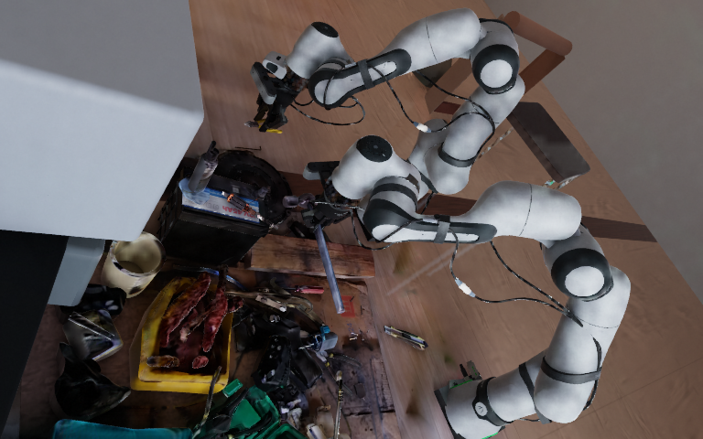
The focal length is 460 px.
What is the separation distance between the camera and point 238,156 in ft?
4.23

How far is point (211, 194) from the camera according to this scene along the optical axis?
0.97m

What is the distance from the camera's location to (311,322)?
3.836 ft

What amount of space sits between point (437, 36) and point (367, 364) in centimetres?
82.9

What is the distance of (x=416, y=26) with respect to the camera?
1.07 m

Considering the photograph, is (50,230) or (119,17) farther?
(50,230)

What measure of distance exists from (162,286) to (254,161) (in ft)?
1.54

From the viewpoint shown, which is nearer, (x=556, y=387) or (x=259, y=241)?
(x=556, y=387)

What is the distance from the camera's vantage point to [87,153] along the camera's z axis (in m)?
0.43

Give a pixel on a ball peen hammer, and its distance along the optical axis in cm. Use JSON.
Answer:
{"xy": [340, 307], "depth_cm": 108.0}

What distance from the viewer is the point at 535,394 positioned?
1.02 meters

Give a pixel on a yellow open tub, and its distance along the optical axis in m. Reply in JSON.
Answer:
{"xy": [146, 339], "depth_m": 0.819}

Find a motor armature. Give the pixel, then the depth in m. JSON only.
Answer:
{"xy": [231, 200], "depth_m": 0.974}

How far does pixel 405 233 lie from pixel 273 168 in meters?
0.60

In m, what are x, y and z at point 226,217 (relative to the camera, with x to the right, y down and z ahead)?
(-0.263, -0.005, 0.964)

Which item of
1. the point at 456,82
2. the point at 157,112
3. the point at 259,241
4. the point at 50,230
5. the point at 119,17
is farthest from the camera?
the point at 456,82

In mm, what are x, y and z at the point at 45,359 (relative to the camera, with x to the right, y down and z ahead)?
(-531, 244, 795)

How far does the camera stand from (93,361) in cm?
79.3

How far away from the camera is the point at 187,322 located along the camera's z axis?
2.928ft

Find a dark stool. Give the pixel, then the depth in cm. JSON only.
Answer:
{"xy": [526, 117], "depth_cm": 162.0}

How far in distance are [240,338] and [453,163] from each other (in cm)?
70.5
